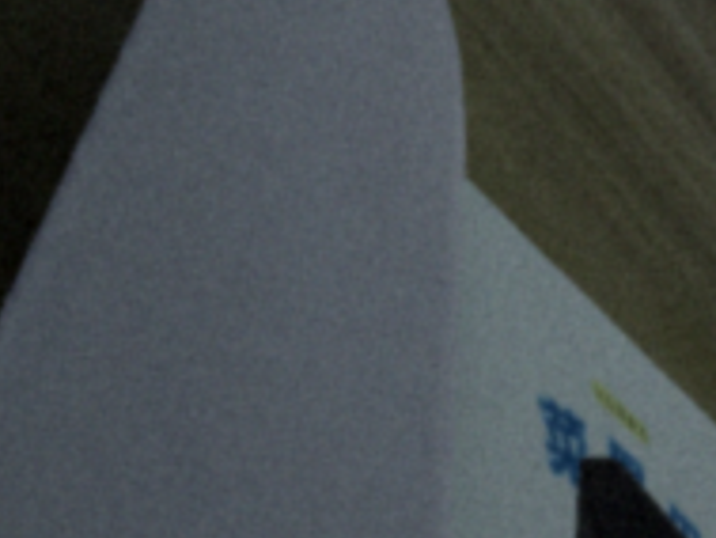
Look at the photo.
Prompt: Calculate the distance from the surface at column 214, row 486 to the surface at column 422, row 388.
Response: Approximately 3.4 inches.

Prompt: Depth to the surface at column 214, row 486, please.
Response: Approximately 3.9 inches.

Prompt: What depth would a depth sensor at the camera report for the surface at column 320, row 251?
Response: Approximately 5.4 inches.

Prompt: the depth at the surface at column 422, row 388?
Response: Approximately 7.1 inches.

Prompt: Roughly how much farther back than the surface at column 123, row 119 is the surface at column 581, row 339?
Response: Approximately 8.8 inches.

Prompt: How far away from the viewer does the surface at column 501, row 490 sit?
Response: Approximately 9.4 inches.

